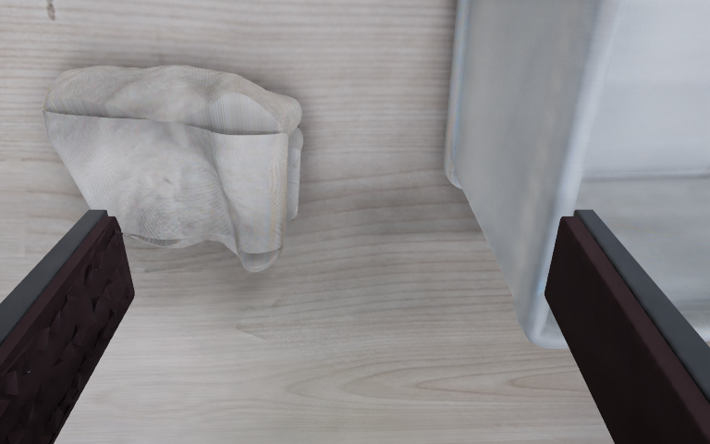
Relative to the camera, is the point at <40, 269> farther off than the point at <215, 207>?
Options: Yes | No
No
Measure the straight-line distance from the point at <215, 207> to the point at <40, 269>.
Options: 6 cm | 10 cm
10 cm
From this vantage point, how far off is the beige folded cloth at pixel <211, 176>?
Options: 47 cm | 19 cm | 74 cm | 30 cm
19 cm
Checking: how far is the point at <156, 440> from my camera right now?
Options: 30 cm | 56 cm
30 cm
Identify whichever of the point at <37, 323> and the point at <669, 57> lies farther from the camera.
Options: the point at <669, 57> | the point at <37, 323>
the point at <669, 57>
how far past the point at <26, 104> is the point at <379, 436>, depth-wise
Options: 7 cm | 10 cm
10 cm
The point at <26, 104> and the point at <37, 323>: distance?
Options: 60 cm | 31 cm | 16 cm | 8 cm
16 cm
